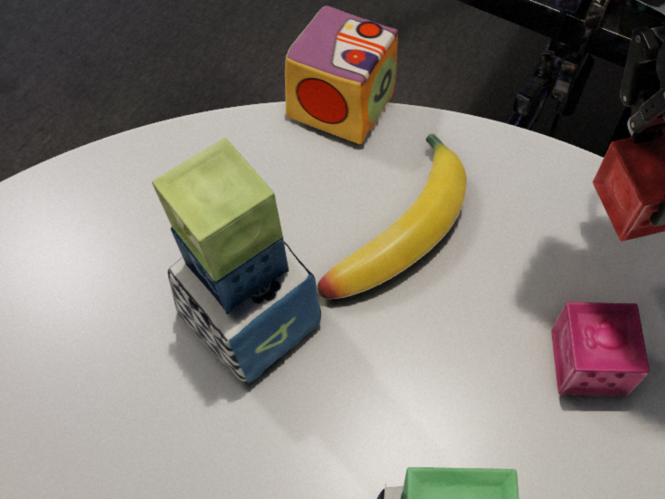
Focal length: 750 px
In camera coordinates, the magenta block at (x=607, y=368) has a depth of 53 centimetres.
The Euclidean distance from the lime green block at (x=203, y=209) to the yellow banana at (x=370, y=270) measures 19 centimetres.
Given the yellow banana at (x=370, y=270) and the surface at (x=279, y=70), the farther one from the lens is the surface at (x=279, y=70).
